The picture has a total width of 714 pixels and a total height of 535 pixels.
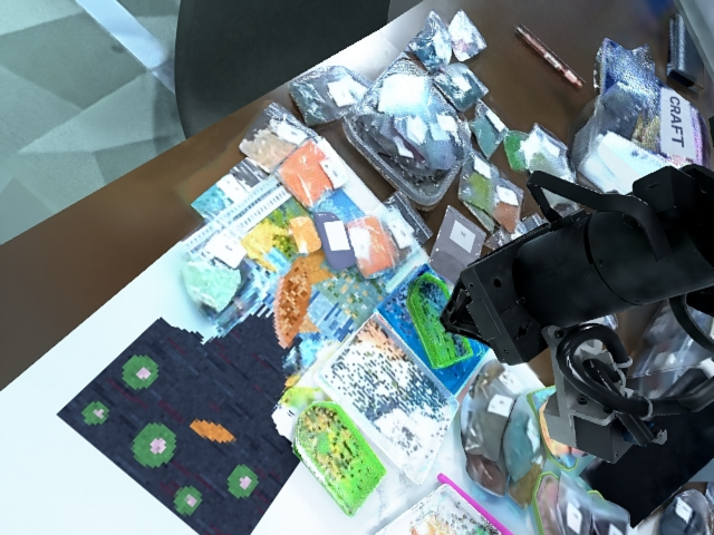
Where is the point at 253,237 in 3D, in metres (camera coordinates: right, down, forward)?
(-0.085, -0.024, 0.437)

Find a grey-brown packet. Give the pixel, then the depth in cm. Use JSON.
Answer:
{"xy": [491, 405], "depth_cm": 48.1}

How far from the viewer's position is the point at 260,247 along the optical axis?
1.433ft

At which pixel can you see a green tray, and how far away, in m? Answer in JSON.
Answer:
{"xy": [335, 441], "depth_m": 0.405}

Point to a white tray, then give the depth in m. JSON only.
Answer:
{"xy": [416, 409], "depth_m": 0.450}

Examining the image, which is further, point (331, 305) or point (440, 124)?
point (440, 124)

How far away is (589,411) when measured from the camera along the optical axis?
32.1 cm

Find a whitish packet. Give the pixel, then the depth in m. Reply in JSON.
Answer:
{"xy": [468, 39], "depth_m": 0.670}

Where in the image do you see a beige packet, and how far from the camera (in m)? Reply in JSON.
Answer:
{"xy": [280, 142], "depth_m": 0.478}

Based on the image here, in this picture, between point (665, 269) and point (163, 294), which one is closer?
point (665, 269)

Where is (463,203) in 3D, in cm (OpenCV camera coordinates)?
(11.5, -6.9, 57.4)

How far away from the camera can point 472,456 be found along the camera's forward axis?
18.01 inches

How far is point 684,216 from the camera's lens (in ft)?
0.74

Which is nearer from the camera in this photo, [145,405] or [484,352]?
[145,405]

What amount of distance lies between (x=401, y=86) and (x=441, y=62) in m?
0.10

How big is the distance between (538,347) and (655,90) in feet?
2.48

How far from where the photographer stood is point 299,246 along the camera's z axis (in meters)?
0.45

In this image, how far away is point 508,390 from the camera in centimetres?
49.8

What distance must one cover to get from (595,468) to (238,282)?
385 millimetres

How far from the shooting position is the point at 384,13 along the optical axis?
36.55 inches

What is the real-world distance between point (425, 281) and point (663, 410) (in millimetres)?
235

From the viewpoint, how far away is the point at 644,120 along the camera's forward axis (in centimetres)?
82.1
